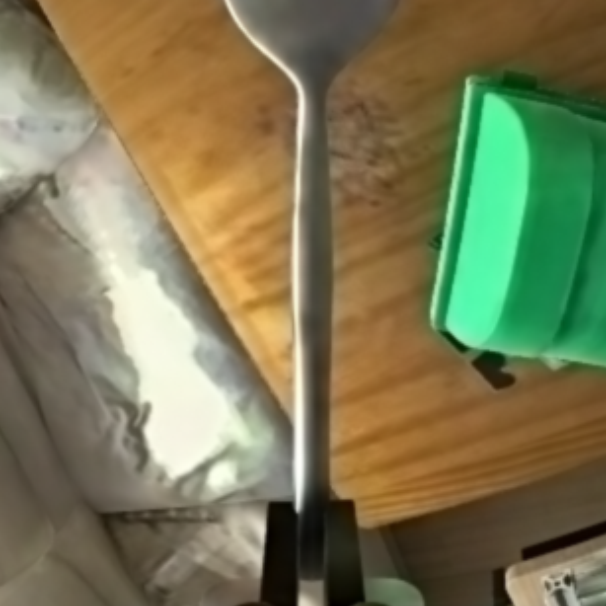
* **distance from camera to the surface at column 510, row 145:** 12.7 cm
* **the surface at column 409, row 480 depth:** 28.0 cm
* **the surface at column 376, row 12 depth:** 9.1 cm
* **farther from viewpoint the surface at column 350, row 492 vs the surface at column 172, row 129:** The surface at column 350, row 492
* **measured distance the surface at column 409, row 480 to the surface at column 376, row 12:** 23.9 cm
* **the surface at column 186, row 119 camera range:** 23.7 cm
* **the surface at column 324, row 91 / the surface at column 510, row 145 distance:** 5.4 cm
